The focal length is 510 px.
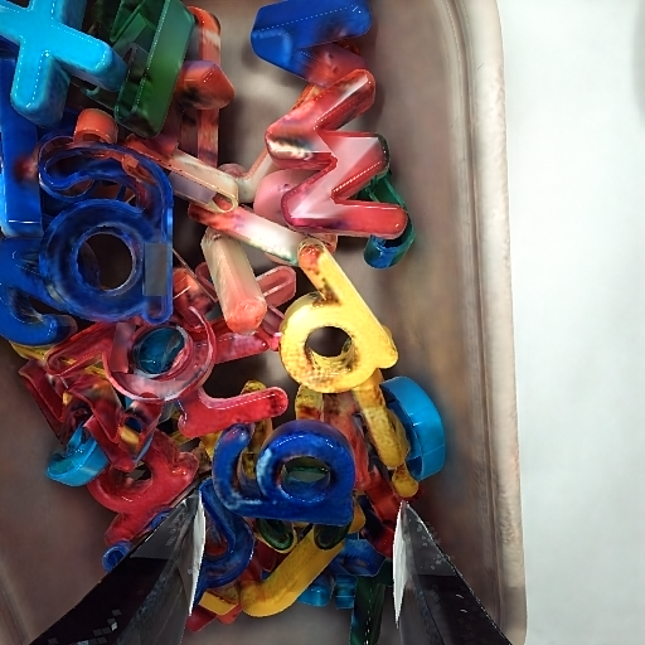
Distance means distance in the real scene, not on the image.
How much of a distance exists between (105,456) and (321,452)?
0.167 feet

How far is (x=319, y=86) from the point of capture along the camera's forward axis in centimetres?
10.7

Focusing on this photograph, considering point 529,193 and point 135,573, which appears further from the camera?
point 529,193

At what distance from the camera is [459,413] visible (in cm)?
10.3

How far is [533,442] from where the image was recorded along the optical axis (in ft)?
0.498

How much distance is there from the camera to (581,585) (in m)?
0.168

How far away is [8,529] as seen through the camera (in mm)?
106

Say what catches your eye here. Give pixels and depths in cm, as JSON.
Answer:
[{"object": "red letter", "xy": [315, 203], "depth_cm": 9.9}, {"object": "blue letter", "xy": [315, 500], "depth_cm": 11.4}]

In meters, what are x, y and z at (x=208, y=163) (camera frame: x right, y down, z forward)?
(-0.025, -0.035, 0.111)

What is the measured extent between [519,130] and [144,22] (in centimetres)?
8.8

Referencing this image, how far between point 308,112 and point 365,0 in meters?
0.021

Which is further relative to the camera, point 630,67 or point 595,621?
point 595,621

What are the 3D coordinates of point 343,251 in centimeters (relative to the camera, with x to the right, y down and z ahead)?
(0.5, -1.8, 13.0)

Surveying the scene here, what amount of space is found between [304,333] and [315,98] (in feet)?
0.154

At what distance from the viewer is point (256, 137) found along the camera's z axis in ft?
0.398

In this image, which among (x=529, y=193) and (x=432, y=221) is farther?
(x=529, y=193)

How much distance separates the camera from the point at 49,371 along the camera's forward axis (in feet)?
0.341

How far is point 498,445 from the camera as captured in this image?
3.68 inches
